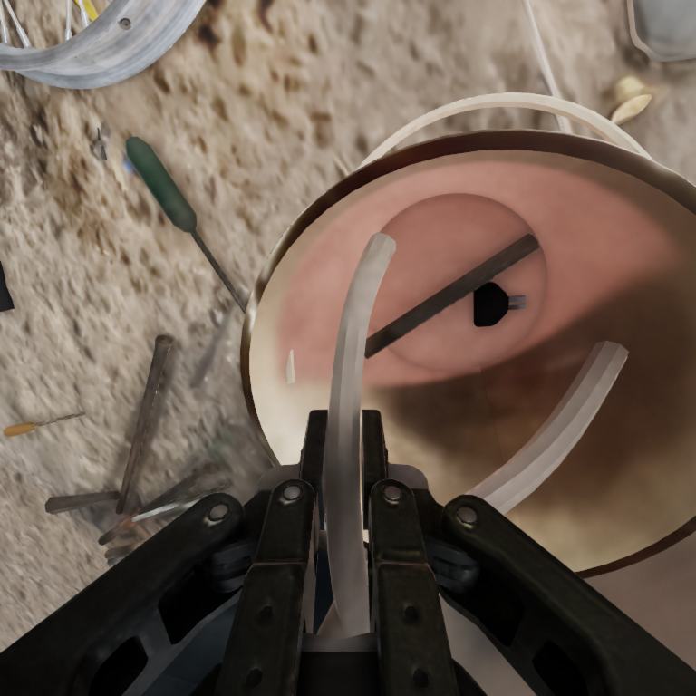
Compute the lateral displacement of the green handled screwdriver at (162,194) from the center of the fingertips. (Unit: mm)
181 millimetres to the left

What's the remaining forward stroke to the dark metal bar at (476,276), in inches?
6.6 inches

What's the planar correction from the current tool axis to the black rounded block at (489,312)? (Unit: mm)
127 millimetres to the right, 11 millimetres down

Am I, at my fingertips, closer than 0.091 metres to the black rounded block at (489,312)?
No

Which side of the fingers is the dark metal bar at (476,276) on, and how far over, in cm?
10.6 centimetres to the right

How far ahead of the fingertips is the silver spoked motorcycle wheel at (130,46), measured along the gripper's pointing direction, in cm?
26.7 centimetres

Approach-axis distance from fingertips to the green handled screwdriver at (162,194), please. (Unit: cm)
25.7 centimetres

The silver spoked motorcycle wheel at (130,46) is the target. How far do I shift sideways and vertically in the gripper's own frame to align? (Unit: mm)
187 millimetres to the left, 201 millimetres up

